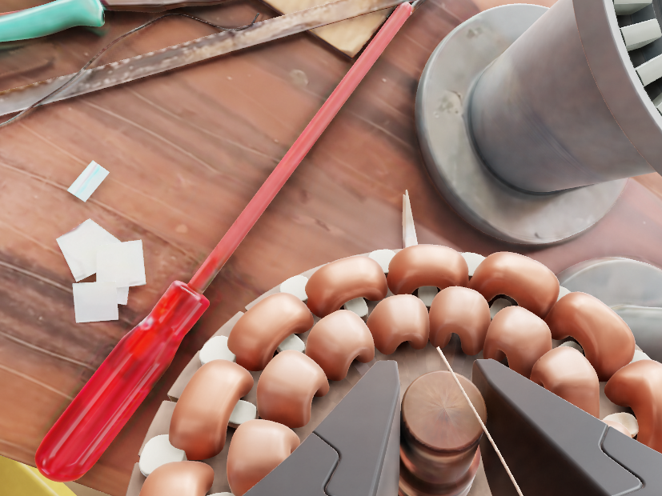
Question: need to line up on the hacksaw blade seen at x=278, y=30, how much each way
A. left by 6.2 centimetres; up by 9.5 centimetres
B. left by 6.2 centimetres; down by 9.5 centimetres
C. right by 6.2 centimetres; up by 9.5 centimetres
D. right by 6.2 centimetres; down by 9.5 centimetres
Answer: A

Question: Determine whether the small white paper square seen at x=86, y=302 is within 10 centimetres of the end-effector fingertips.
A. No
B. Yes
Answer: A

Question: For the hand to aim right at the long red handled screwdriver seen at x=72, y=445, up or down according to its camera?
A. up
B. down
Answer: B

Question: How much distance separates the camera from the long red handled screwdriver seen at x=72, y=445?
A. 23.6 centimetres
B. 44.0 centimetres
C. 12.7 centimetres
D. 81.7 centimetres
Answer: A

Question: How far should the hand move laterally to line up with the long red handled screwdriver seen at x=72, y=445?
A. right by 14.7 centimetres
B. left by 14.7 centimetres
Answer: B

Question: What is the remaining forward travel for the fingers to reach the hacksaw blade seen at x=278, y=30?
A. 15.1 centimetres
B. 31.8 centimetres
C. 10.4 centimetres
D. 21.9 centimetres
Answer: D

